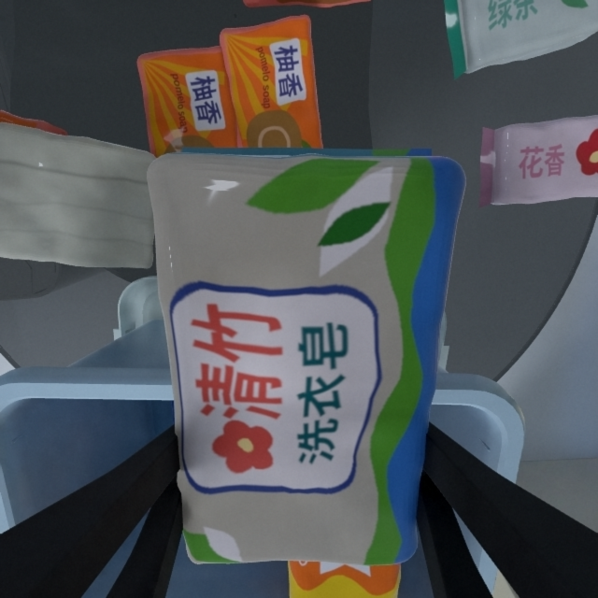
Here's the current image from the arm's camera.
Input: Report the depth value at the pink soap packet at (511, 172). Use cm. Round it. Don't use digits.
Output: twenty-nine centimetres
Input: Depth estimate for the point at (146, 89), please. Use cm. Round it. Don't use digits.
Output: twenty-seven centimetres
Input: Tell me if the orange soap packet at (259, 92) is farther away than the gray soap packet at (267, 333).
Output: yes
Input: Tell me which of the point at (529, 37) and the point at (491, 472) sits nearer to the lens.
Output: the point at (491, 472)
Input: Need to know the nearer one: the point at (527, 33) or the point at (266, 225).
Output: the point at (266, 225)
